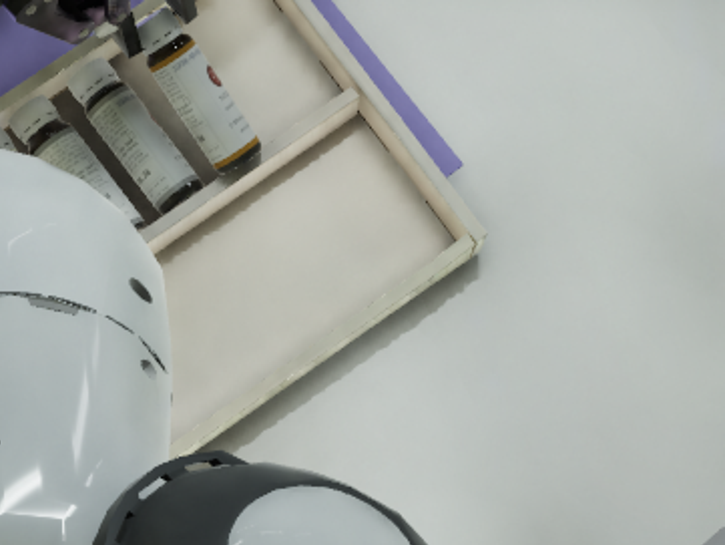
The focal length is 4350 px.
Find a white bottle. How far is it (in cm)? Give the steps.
Location: (175, 67)
Endpoints: (164, 45), (243, 162)
Span in the image = sqrt((243 - 164)^2 + (162 - 45)^2) = 141 px
Real span ≈ 6.4 cm
Distance = focal length * real span / span in the image = 4350 * 6.4 / 141 = 197.4 cm
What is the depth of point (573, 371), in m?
1.986
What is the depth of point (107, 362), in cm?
147.9
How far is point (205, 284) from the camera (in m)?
1.992
